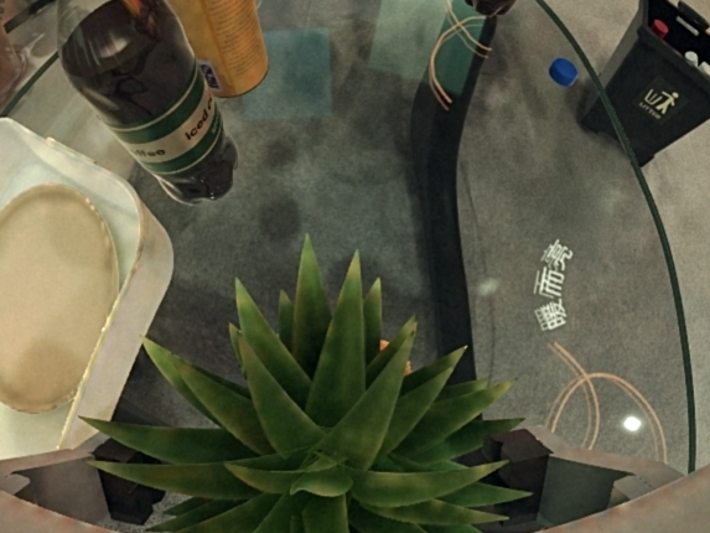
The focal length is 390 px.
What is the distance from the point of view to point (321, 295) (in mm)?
94

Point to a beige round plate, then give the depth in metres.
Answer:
[66, 247], 0.273 metres

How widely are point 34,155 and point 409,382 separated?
39.7 cm

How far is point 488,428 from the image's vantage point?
0.319 feet

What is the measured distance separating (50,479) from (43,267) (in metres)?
0.30

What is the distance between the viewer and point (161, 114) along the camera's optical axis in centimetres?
17.0

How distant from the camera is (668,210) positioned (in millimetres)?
733

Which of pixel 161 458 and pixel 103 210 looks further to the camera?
pixel 103 210

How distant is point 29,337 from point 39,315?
0.02 metres

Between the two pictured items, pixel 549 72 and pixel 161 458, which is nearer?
pixel 161 458

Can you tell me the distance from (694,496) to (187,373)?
0.08 meters

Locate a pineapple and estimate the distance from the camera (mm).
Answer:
(372,439), 58 mm

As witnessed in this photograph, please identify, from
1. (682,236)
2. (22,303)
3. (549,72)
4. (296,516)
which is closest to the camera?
(296,516)

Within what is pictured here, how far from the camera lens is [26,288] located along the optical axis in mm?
263

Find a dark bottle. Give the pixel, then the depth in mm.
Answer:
[181, 125], 188 mm

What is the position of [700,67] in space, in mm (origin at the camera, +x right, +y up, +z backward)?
(672, 360, -479)

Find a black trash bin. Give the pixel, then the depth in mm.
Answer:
(656, 48), 469 mm

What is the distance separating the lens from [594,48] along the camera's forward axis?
0.85m

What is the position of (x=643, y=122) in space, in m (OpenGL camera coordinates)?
(0.617, 0.290, -0.641)

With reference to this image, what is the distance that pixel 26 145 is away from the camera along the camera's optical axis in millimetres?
265

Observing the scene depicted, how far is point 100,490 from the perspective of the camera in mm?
64
